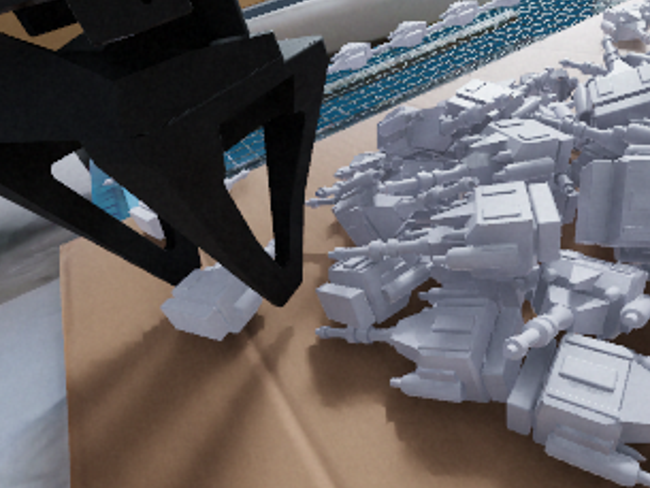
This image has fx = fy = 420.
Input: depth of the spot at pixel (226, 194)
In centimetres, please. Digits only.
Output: 10.5
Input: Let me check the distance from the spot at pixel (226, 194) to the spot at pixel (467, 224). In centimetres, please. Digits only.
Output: 6.2
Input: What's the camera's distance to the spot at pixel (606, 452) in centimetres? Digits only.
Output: 7.7
